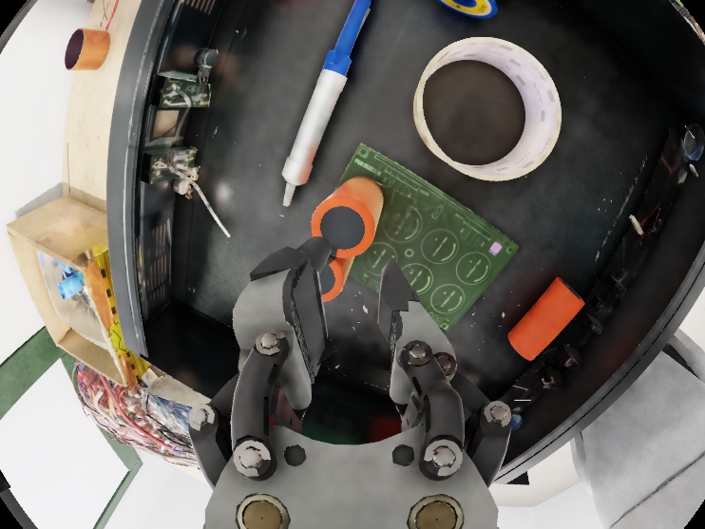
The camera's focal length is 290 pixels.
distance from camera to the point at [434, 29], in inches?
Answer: Approximately 6.1 in.
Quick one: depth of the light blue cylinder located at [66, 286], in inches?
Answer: That's 10.5 in.
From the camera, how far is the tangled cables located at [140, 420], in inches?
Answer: Roughly 14.2 in from the viewpoint.
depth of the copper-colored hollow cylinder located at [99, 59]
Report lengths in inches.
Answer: It's about 7.1 in away.
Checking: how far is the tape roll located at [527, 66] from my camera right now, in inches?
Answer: About 4.9 in.
